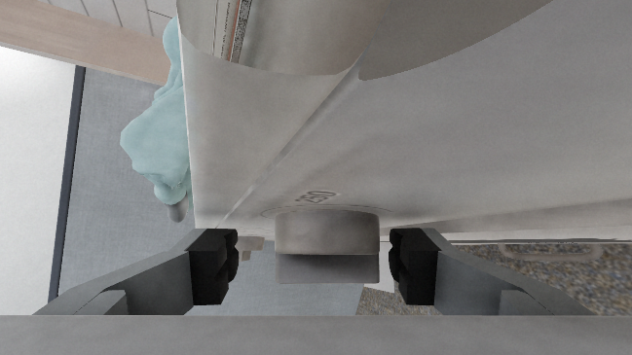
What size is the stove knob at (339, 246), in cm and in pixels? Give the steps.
Actual size ~ 3.3 cm
Endpoints: (274, 246), (379, 246)
Apparent size = 379 - 274 = 105 px
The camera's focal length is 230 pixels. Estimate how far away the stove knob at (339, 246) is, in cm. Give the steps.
Depth = focal length * actual size / apparent size = 230 * 3.3 / 105 = 7.2 cm
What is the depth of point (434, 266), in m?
0.068
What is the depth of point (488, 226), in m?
0.080
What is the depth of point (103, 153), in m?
0.434
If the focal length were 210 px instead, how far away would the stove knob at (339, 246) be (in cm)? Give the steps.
Depth = focal length * actual size / apparent size = 210 * 3.3 / 105 = 6.6 cm
